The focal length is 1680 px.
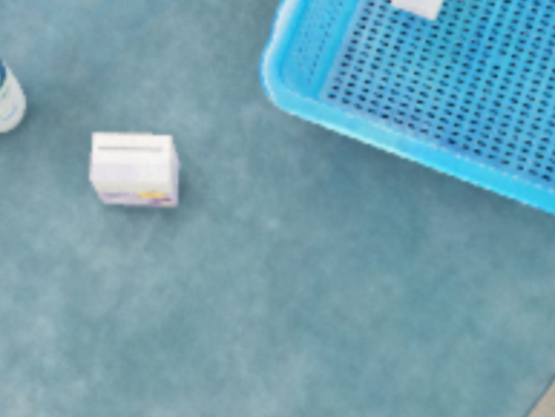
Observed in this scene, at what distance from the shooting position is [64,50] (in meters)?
1.474

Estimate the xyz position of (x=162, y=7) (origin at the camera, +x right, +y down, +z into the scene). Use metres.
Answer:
(-0.101, -0.178, 1.481)

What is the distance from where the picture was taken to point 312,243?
143.2 centimetres

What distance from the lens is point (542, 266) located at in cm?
142.4

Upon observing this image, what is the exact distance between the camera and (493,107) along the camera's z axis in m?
1.447

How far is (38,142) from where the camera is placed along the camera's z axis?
1.457m

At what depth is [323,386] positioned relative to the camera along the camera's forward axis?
140.6 centimetres

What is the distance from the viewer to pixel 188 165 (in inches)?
57.05

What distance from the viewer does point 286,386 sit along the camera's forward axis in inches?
55.37

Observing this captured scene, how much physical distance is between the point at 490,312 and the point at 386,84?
21.1cm

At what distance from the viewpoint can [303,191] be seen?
4.731 feet

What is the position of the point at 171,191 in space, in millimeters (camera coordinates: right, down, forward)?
(-88, -14, 1387)

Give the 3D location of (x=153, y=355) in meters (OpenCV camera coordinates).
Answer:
(-0.104, 0.123, 1.414)

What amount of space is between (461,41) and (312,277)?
0.793 feet

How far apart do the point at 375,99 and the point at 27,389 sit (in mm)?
385

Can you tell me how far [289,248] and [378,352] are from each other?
4.48 inches
